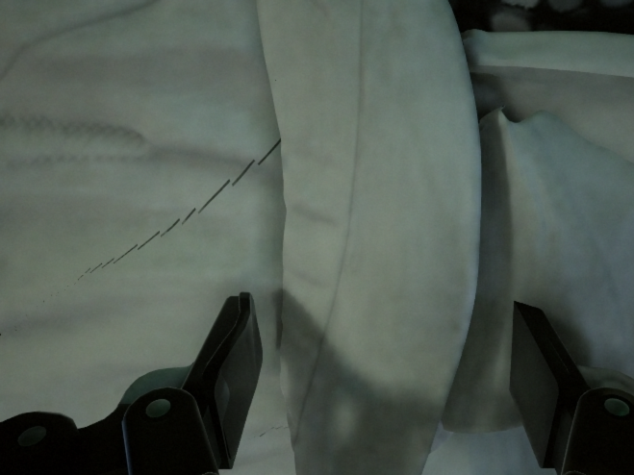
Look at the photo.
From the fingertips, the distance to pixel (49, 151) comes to 10 cm.
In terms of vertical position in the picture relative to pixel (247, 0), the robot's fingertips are further down.
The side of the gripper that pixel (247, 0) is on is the left.
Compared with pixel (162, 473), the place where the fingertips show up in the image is higher.
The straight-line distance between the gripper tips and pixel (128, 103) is 8 cm.
